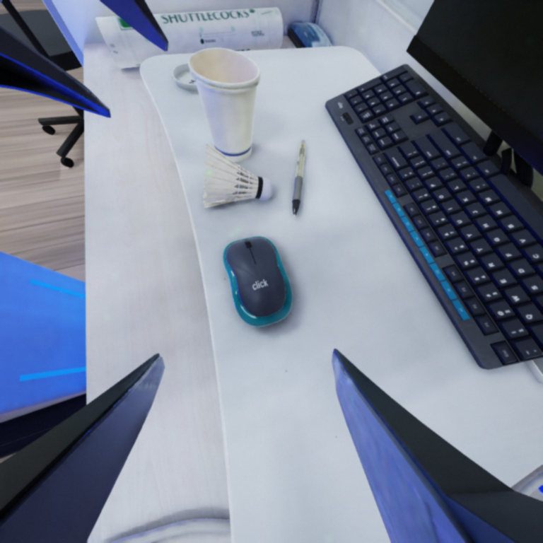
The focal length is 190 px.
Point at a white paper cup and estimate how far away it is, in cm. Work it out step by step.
Position in the image: (228, 75)
Endpoints: (204, 111), (255, 94)
Size in pixels = √((255 − 204)² + (111 − 94)²) = 54 px
True size ≈ 6.0 cm
Depth = focal length × true size ÷ size in pixels = 190 × 6.0 ÷ 54 = 21.1 cm
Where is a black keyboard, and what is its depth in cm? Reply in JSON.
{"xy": [496, 298], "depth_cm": 19.3}
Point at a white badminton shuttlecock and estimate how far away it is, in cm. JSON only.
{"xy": [216, 183], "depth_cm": 19.3}
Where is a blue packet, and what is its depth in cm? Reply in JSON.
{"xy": [312, 35], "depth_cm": 48.0}
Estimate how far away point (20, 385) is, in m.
0.400
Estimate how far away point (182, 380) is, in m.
0.211
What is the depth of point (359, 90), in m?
0.308
